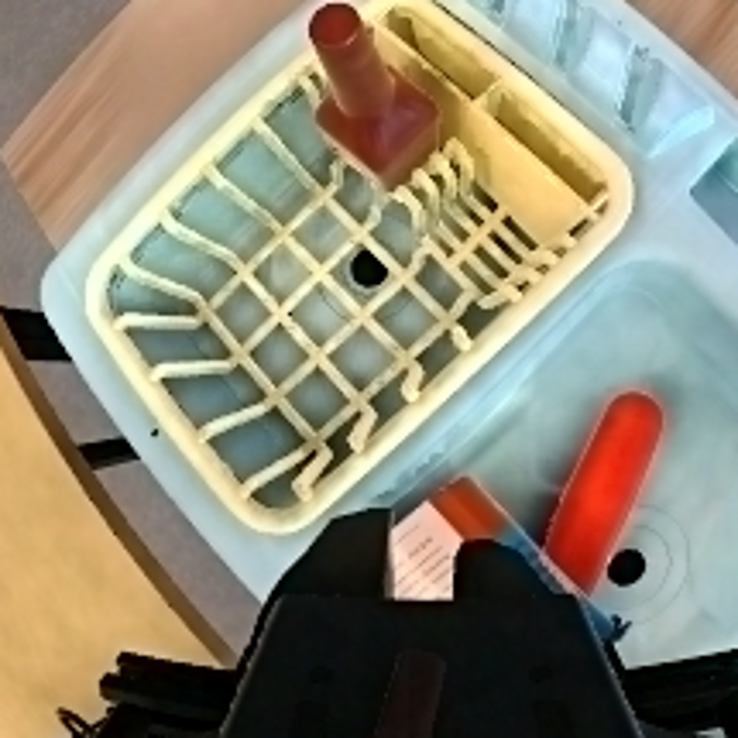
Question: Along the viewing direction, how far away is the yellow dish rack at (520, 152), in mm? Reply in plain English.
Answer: It's about 194 mm away.

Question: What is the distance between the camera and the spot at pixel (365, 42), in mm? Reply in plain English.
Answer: Close to 140 mm.

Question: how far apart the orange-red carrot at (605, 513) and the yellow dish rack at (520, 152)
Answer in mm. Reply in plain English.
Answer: Close to 140 mm.

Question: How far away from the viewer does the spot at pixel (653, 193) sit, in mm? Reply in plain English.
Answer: Depth: 191 mm.

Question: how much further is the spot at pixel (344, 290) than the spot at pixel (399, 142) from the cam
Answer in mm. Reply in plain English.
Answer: Roughly 77 mm.

